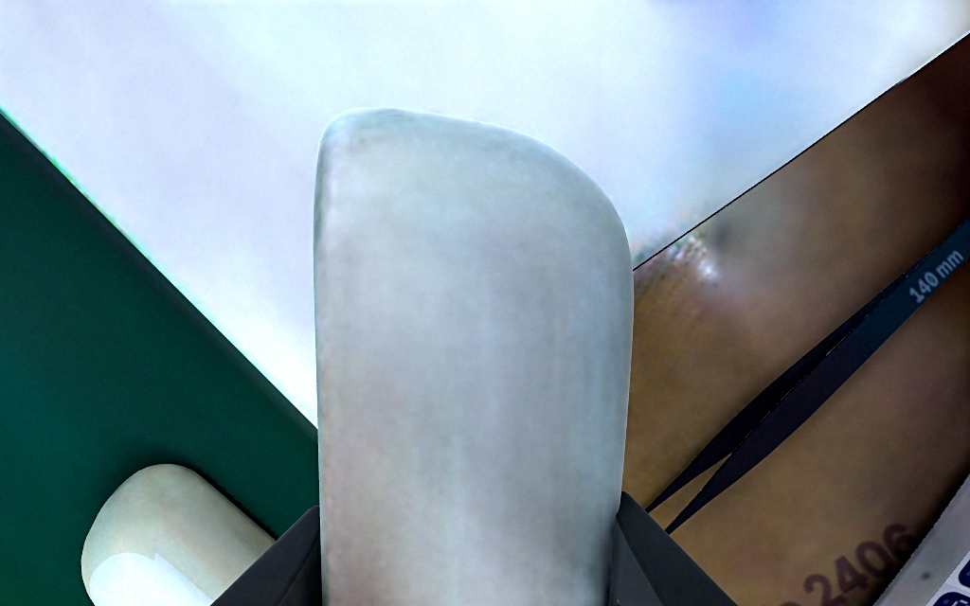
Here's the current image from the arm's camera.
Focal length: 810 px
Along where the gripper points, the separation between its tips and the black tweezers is 9.2 centimeters.
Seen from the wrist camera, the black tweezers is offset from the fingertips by 8.5 centimeters right.
